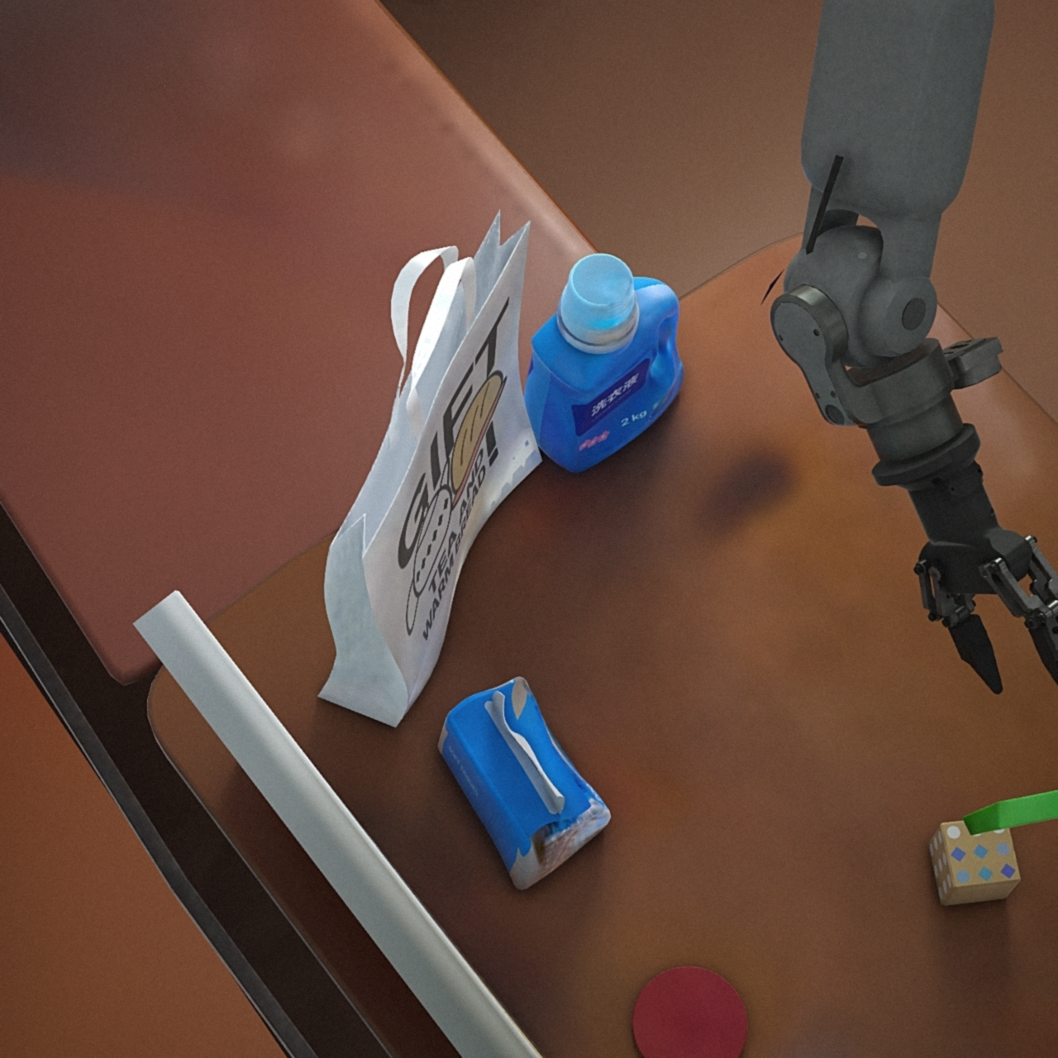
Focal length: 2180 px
Operator: length the blue tissue pack at pixel (507, 720) please
Robot: Around 0.15 m
Operator: Depth reading at the green tissue pack at pixel (1029, 807)?
Robot: Around 1.57 m
Operator: Length of the straight line joining the blue detergent jug at pixel (583, 415) and the tan patterned cube at pixel (993, 869)?
Robot: Around 0.48 m
Operator: Judging from the image, how far is the blue tissue pack at pixel (507, 720) from the white gift bag at pixel (393, 611)?
Robot: Around 0.16 m
Operator: Width of the blue tissue pack at pixel (507, 720) please.
Robot: Around 0.09 m
